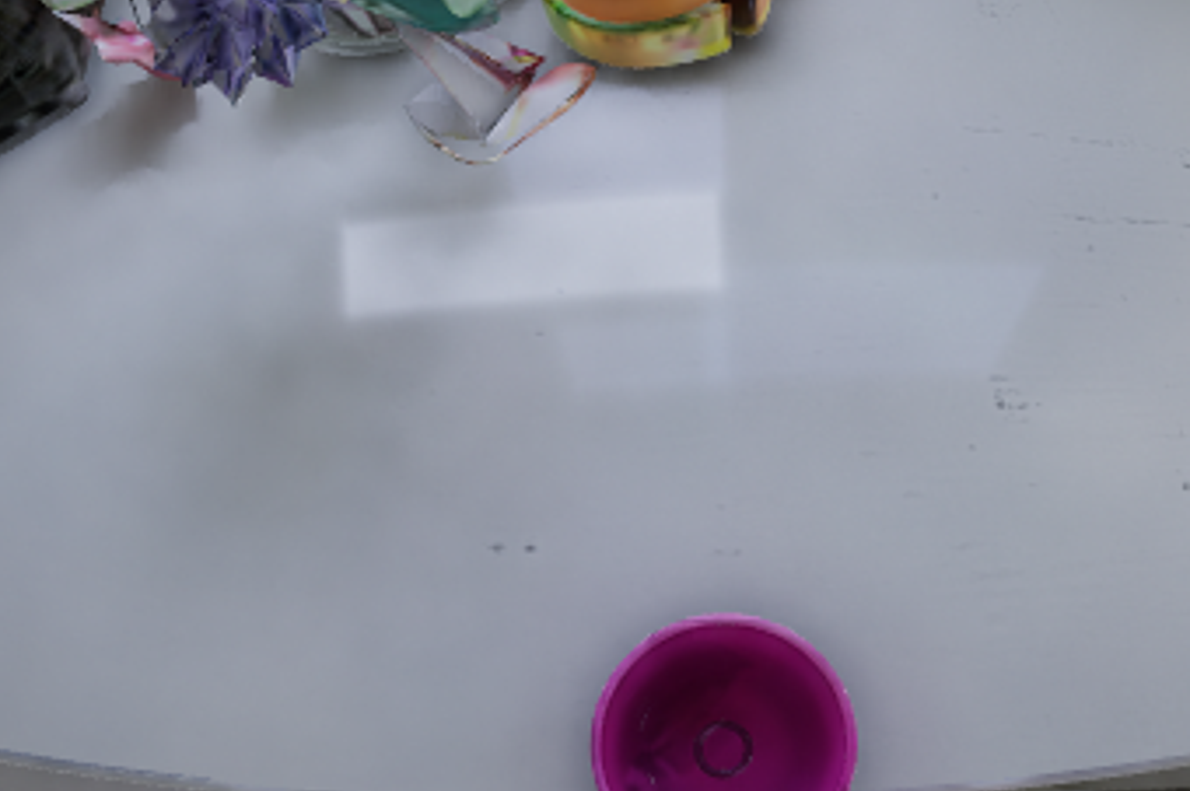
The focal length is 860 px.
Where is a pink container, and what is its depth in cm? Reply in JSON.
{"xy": [722, 771], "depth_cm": 20.7}
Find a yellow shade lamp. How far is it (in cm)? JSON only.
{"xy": [5, 61], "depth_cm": 27.0}
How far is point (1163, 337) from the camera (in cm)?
25.3
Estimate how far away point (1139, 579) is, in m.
0.229
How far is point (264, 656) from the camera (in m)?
0.223
